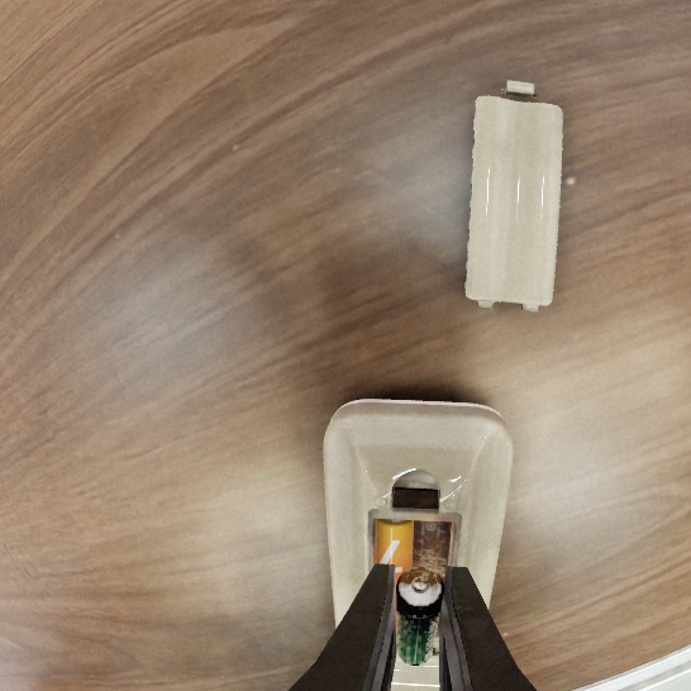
the green battery near (414,599) observed depth	83 millimetres
pixel (43,637) or pixel (190,215) in front	pixel (190,215)
the remote control battery cover near (508,219) depth estimate	111 millimetres
proximity winner pixel (461,248) vs pixel (279,458)	pixel (461,248)
direct distance the green battery near (414,599)–the remote control battery cover near (508,219)	93 millimetres
pixel (398,519) depth from viewpoint	112 millimetres
